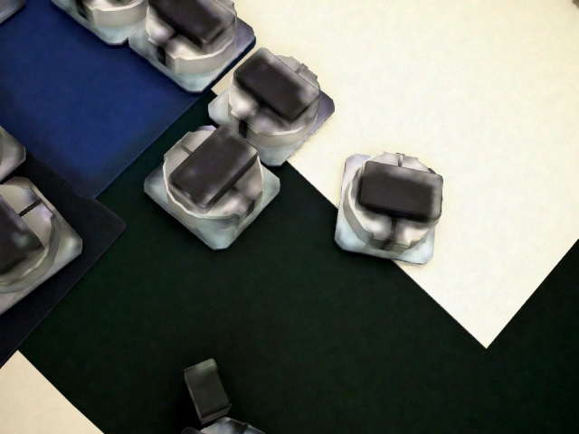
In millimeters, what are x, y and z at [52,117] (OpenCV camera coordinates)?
(-113, -47, 308)

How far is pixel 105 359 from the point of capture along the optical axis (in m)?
0.275

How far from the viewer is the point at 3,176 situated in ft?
0.951

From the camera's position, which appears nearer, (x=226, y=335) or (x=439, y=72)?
(x=226, y=335)

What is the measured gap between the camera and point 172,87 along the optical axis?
1.059ft

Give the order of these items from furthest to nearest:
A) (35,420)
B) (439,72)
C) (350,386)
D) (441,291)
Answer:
1. (439,72)
2. (441,291)
3. (350,386)
4. (35,420)

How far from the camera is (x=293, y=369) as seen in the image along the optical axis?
28.4 centimetres

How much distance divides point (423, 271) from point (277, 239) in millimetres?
71

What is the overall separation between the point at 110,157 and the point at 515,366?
0.212m

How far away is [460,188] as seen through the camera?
0.327 m

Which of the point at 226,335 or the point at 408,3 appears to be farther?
the point at 408,3

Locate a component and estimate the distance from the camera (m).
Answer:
(283, 107), 0.299 m

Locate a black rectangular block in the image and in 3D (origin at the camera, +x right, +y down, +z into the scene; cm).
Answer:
(199,384), at (-3.4, 6.3, 24.2)

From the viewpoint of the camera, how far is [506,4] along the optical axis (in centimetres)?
37.5

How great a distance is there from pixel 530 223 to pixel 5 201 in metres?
0.244

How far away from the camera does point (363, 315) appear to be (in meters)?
0.297

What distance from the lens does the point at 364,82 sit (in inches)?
13.48

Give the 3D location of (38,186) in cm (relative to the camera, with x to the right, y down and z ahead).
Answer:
(-11.5, -1.4, 29.5)

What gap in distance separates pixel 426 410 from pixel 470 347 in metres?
0.037
